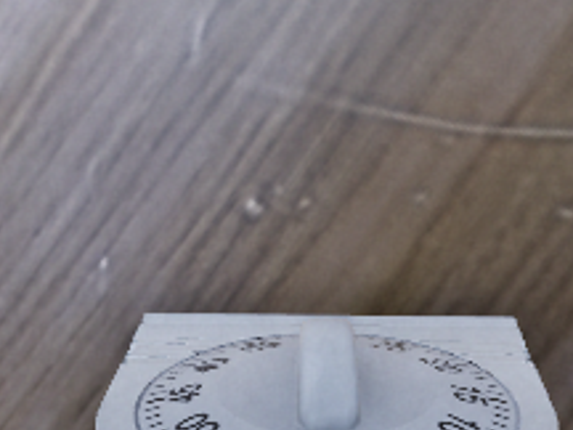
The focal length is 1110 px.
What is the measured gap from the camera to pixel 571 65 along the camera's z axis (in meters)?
0.227

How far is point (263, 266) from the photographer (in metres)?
0.233

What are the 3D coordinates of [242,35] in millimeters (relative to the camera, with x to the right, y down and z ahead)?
(-9, -36, 229)

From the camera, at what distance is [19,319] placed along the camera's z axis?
237 millimetres

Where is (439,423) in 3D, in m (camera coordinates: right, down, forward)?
(0.024, 0.033, 0.173)

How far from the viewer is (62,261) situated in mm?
235

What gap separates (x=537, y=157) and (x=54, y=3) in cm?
10.3

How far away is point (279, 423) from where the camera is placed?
0.172 metres

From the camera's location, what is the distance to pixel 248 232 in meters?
0.233

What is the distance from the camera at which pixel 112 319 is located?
23.6 cm

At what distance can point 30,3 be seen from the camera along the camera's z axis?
0.231 meters

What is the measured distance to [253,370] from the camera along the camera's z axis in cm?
19.1

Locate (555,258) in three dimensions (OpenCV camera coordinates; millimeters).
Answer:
(56, 9, 230)
